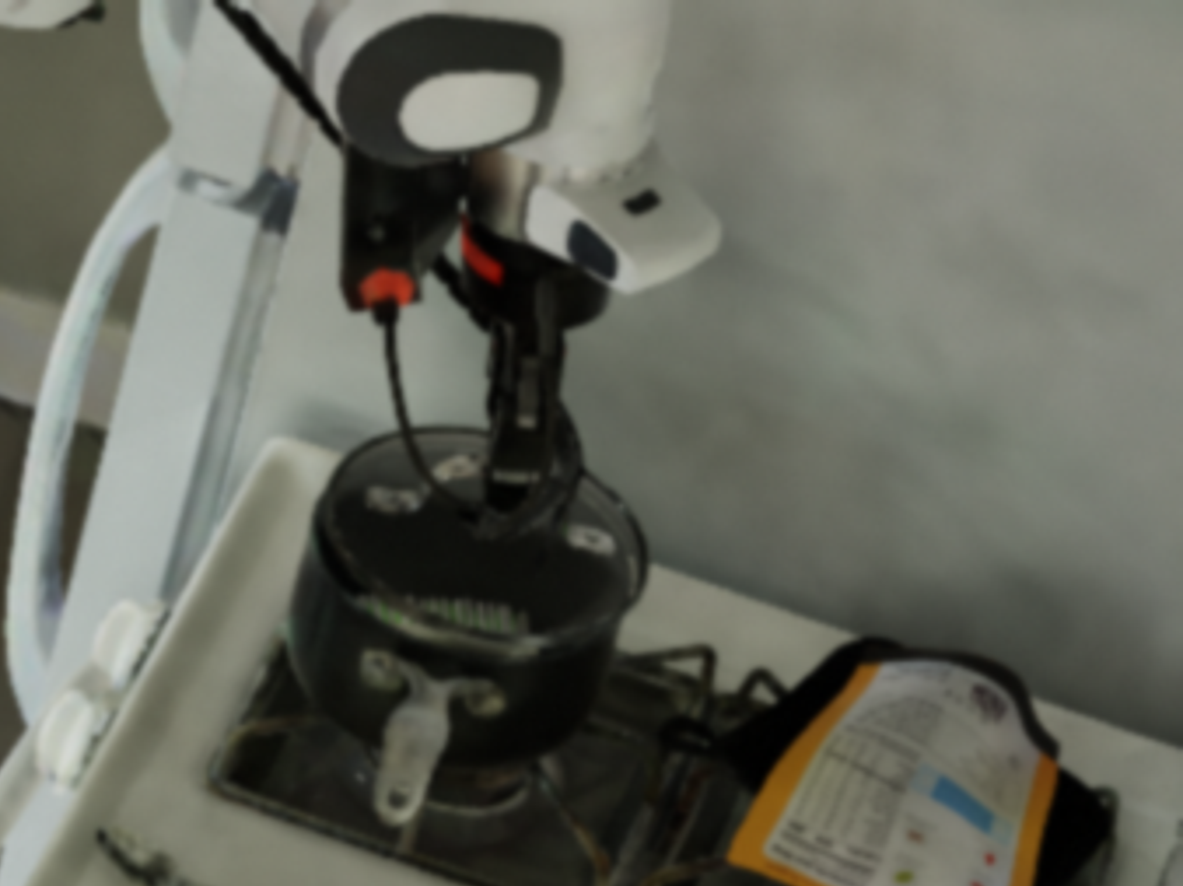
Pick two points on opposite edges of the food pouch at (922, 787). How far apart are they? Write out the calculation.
Actual size ≈ 13.0 cm
Edges: (801, 734), (1038, 839)
Apparent size = √((1038 - 801)² + (839 - 734)²) = 259 px
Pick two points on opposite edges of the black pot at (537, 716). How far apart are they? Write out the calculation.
Actual size ≈ 14.9 cm
Edges: (287, 627), (559, 746)
Apparent size = √((559 - 287)² + (746 - 627)²) = 297 px
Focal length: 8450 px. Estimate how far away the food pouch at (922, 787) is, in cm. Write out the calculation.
Distance = focal length · actual size / apparent size = 8450 · 13.0 / 259 = 424.1 cm
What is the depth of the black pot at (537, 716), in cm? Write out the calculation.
Distance = focal length · actual size / apparent size = 8450 · 14.9 / 297 = 423.9 cm
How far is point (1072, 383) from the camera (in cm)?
433.0
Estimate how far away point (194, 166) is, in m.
4.425
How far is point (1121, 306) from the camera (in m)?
4.294
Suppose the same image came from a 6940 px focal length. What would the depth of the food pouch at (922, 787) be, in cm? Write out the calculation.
Distance = focal length · actual size / apparent size = 6940 · 13.0 / 259 = 348.3 cm
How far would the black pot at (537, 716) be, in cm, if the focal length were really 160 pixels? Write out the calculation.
Distance = focal length · actual size / apparent size = 160 · 14.9 / 297 = 8.0 cm
